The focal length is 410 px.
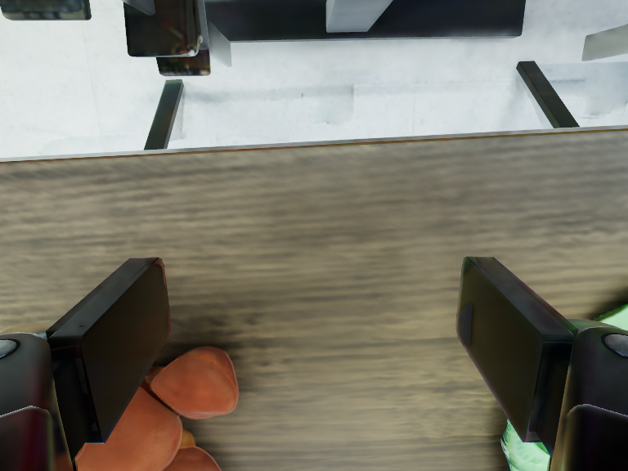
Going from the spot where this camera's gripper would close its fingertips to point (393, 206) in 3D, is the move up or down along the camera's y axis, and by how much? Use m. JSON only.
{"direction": "up", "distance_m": 0.021}

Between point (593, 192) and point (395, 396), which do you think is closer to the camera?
point (593, 192)

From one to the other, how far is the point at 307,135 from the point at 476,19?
1.195ft

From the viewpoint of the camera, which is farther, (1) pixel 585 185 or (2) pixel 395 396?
(2) pixel 395 396

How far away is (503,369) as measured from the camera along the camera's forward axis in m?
0.078

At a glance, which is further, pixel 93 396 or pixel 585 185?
pixel 585 185

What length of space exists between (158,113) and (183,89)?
0.112m

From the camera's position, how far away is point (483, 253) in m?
0.127

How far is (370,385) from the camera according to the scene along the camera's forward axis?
0.141 meters

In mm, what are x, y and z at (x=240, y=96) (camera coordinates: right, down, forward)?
(-141, -267, 787)

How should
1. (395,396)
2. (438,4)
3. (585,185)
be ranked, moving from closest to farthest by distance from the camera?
(585,185)
(395,396)
(438,4)

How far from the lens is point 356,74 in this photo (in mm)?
780

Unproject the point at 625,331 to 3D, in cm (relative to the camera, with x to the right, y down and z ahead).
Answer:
(4.6, 1.4, 6.0)

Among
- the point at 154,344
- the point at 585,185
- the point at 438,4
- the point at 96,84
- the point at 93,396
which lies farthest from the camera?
the point at 96,84

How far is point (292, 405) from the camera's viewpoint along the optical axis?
14.3 centimetres

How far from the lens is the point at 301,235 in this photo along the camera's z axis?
0.124 metres

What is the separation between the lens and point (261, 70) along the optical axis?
77.4 centimetres

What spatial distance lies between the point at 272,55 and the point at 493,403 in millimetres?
752

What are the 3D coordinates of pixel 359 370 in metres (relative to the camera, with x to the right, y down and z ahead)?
(0.015, 0.046, 0.139)

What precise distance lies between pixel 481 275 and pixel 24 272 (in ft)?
0.431

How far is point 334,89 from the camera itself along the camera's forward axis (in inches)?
30.96

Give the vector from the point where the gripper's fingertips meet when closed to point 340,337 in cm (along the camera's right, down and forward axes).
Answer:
(1.0, 2.1, 2.4)

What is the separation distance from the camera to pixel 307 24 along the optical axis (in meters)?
0.727

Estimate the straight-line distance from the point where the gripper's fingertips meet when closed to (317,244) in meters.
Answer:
0.017

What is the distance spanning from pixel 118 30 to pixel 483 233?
2.745 ft

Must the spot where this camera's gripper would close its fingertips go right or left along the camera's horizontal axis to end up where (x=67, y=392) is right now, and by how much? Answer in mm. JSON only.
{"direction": "left", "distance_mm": 37}

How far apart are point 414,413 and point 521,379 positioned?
0.083 m
